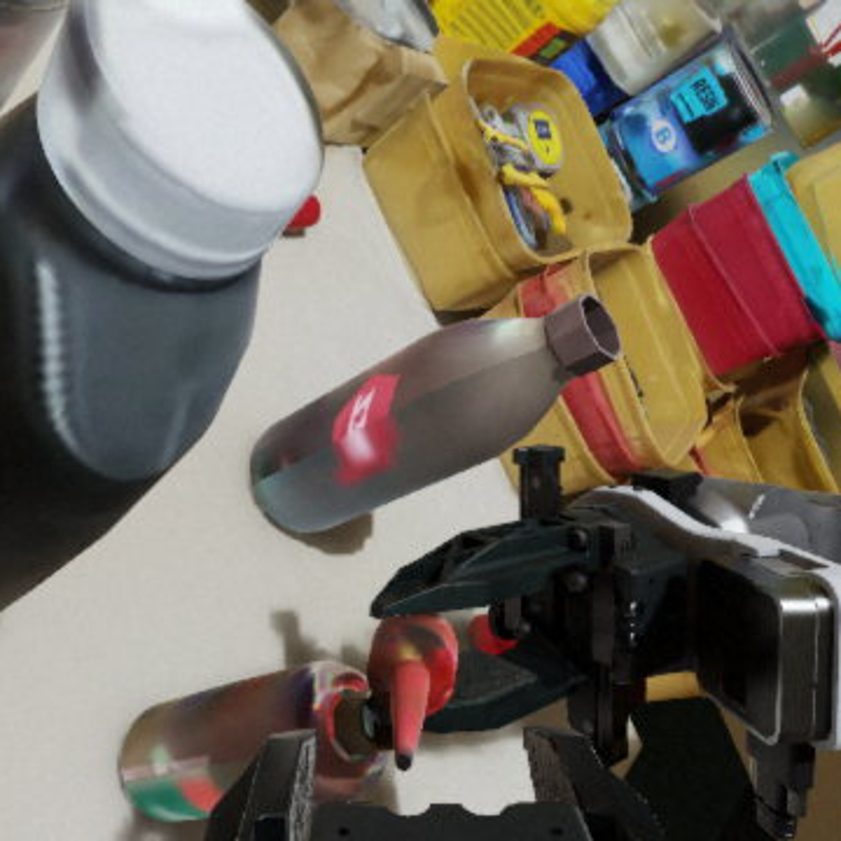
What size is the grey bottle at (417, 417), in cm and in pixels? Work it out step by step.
Actual size ≈ 19.3 cm
Edge pixels: (258, 497), (612, 320)
Size in the image = √((612 − 258)² + (497 − 320)²) = 396 px
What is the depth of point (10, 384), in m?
0.144
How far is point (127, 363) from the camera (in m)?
0.145
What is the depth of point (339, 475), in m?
0.376
